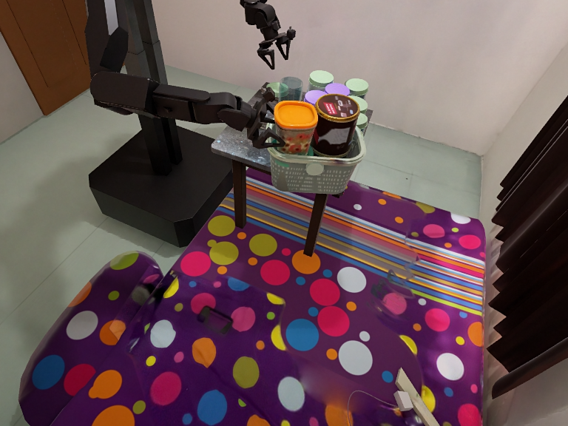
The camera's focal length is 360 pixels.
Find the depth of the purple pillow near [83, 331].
Roughly 129 centimeters from the viewpoint.
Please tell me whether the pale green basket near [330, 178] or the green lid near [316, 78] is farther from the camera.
The green lid is further.
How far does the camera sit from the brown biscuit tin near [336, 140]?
I'd say 104 centimeters.
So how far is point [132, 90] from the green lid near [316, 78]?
It's about 72 centimeters.
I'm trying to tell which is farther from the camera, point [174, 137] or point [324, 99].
Point [174, 137] is deeper.
